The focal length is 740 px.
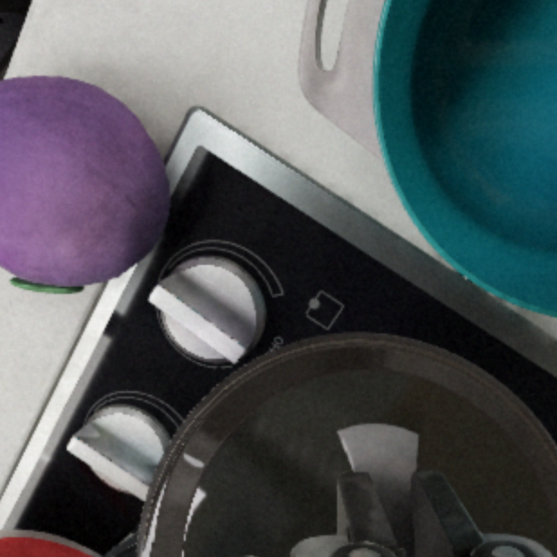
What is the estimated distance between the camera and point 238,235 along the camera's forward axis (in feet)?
0.92

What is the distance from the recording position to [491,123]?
25.4 cm

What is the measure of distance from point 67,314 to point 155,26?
11.7 centimetres

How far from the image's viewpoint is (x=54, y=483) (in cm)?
32.6

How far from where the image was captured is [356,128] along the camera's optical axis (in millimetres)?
187

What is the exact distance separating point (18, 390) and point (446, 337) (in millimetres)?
186

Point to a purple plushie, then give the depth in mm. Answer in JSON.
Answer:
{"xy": [13, 163], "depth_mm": 231}

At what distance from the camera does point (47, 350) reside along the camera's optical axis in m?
0.32

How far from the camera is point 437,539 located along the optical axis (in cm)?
13.9

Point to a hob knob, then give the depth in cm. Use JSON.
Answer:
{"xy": [190, 298], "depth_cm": 27.3}

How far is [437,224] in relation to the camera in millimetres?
203

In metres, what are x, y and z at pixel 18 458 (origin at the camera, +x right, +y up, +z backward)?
(-0.119, -0.082, -0.327)

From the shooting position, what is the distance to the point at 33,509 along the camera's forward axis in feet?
1.09

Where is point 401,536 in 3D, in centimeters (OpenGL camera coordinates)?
(2.7, -5.7, -15.9)
